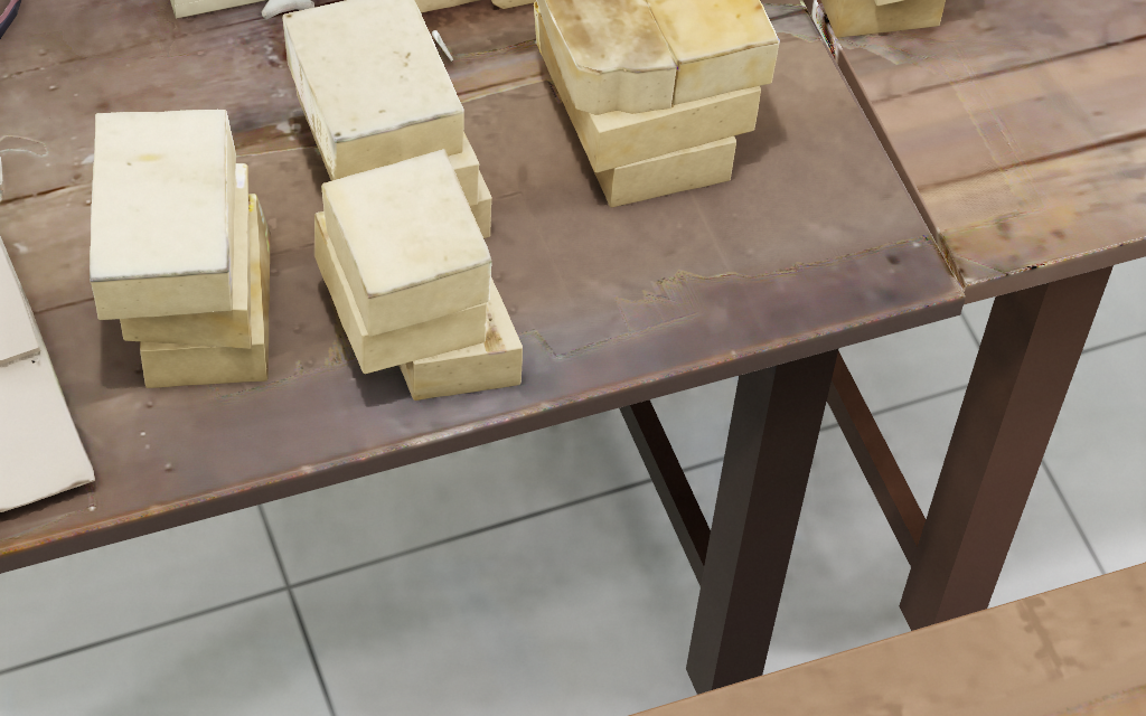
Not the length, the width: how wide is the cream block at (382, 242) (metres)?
0.10
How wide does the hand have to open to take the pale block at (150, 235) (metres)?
0.10
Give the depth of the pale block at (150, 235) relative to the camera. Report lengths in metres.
1.81
